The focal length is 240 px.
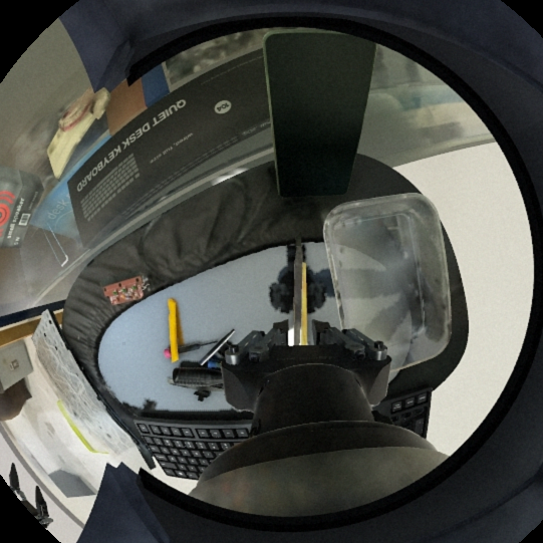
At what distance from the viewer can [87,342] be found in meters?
0.282

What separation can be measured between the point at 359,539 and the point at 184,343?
293 millimetres

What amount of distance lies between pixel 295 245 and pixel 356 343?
0.146 meters

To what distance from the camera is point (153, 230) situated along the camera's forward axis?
0.845 feet

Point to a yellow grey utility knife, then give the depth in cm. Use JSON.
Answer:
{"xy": [301, 282], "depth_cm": 24.7}

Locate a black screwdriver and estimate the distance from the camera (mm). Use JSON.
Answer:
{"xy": [184, 377], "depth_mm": 253}

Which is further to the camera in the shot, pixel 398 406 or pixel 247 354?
pixel 398 406

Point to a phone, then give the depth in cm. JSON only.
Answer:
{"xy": [300, 78], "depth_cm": 12.2}

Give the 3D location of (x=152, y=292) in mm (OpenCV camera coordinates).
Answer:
(-145, 24, 266)

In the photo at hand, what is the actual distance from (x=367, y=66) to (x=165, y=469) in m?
0.550

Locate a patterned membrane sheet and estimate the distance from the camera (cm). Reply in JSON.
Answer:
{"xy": [84, 413], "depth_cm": 28.5}

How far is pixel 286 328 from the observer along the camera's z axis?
0.183 m

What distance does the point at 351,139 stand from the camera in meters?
0.167

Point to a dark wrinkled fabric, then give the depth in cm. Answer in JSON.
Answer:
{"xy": [195, 225], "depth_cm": 25.3}

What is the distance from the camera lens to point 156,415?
0.286m

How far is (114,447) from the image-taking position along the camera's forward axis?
286 mm

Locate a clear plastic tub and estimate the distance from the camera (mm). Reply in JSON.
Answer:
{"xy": [366, 243], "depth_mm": 234}

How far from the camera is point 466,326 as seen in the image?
233 millimetres

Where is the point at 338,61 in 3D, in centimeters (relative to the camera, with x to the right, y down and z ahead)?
(3.9, -13.4, 10.8)

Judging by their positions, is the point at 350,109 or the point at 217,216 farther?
the point at 217,216

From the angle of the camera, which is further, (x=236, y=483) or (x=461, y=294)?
(x=461, y=294)

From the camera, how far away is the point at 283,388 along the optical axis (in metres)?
0.078

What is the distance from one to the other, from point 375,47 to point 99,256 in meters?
0.360
